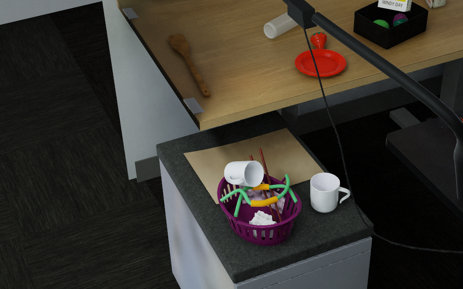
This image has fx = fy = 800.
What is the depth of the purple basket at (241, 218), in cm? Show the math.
Actual size ≈ 18.2 cm
Edges: (225, 212), (301, 207)
Apparent size = √((301 − 225)² + (212 − 207)²) = 76 px
Depth = focal length × actual size / apparent size = 800 × 18.2 / 76 = 191.6 cm
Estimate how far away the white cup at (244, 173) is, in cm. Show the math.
Actual size ≈ 9.9 cm
Edges: (224, 173), (263, 173)
Apparent size = 263 − 224 = 39 px
Depth = focal length × actual size / apparent size = 800 × 9.9 / 39 = 203.1 cm
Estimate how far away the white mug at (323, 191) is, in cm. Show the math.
Actual size ≈ 9.4 cm
Edges: (310, 203), (339, 179)
Apparent size = √((339 − 310)² + (203 − 179)²) = 38 px
Depth = focal length × actual size / apparent size = 800 × 9.4 / 38 = 197.9 cm
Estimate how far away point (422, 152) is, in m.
1.93
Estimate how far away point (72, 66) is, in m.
3.67
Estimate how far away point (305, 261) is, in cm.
193.2
